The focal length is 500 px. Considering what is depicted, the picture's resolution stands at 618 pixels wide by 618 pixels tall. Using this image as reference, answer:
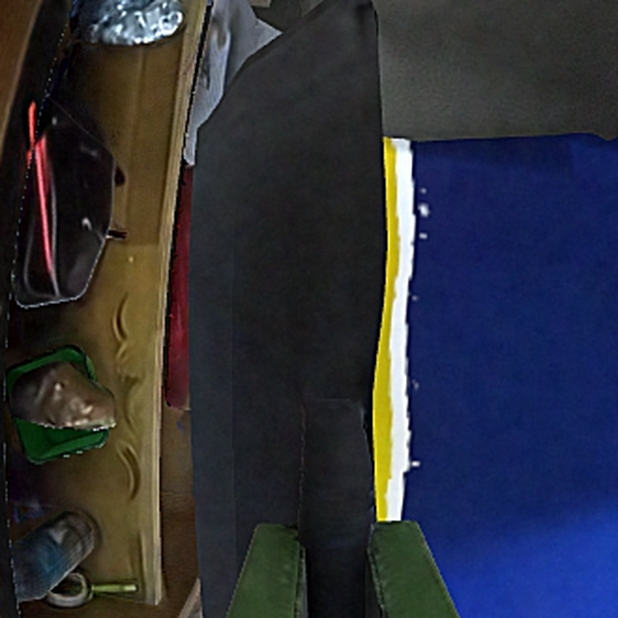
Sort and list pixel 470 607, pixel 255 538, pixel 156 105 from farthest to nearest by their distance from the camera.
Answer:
pixel 156 105 → pixel 470 607 → pixel 255 538

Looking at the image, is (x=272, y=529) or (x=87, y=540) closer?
(x=272, y=529)

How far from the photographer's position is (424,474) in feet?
0.689

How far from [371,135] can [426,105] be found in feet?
0.567

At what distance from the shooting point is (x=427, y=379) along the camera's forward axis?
213 mm

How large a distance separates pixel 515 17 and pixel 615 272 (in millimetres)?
146

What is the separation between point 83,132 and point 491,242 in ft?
1.455

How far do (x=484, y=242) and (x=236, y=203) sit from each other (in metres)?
0.152

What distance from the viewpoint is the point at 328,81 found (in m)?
0.078

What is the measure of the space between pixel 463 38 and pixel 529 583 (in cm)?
27.7

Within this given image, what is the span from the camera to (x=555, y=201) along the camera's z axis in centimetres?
21.7

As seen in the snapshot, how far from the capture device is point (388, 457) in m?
0.211

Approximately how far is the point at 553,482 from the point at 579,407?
3.8 cm

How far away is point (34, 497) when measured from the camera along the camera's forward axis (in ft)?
1.739

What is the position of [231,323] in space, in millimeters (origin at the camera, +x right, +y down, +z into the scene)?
(-15, 3, 95)

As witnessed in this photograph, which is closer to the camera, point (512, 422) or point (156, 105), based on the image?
point (512, 422)

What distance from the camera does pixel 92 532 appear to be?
518 mm

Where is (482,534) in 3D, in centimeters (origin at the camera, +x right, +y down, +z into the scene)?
(8.0, 10.5, 20.8)

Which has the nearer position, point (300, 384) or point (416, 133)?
point (300, 384)

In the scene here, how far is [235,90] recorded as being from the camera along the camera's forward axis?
10.3 cm

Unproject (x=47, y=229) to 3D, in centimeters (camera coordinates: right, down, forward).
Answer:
(-24.5, -7.5, 42.3)

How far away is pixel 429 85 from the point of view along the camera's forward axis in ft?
0.727

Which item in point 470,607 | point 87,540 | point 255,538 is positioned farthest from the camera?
point 87,540
